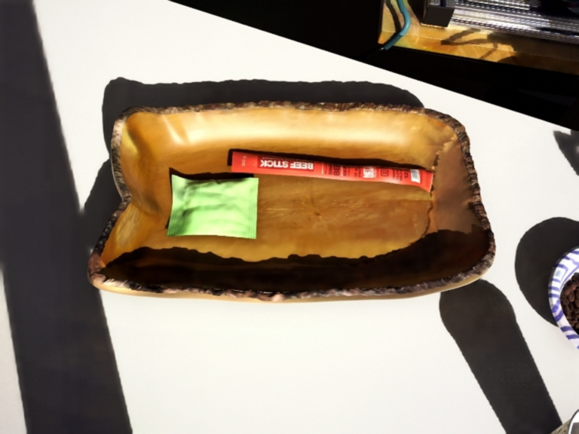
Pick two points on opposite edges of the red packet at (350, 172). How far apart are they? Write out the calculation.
Real span ≈ 24.6 cm
Edge pixels: (232, 161), (431, 181)
Apparent span = √((431 - 232)² + (181 - 161)²) = 200 px
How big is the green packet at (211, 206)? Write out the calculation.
Real span ≈ 9.9 cm
Edge pixels: (172, 205), (256, 208)
Apparent span = √((256 - 172)² + (208 - 205)²) = 84 px
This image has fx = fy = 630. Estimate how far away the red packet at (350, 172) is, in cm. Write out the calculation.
Depth = focal length · real span / apparent span = 630 · 24.6 / 200 = 77.5 cm
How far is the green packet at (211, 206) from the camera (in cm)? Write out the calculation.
Depth = focal length · real span / apparent span = 630 · 9.9 / 84 = 74.2 cm
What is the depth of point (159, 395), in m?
0.646
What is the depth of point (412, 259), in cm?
73.0
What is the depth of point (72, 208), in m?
0.740
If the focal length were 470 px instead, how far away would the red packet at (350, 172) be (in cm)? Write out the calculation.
Depth = focal length · real span / apparent span = 470 · 24.6 / 200 = 57.8 cm
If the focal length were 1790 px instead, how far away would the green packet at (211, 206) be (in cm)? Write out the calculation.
Depth = focal length · real span / apparent span = 1790 · 9.9 / 84 = 211.0 cm
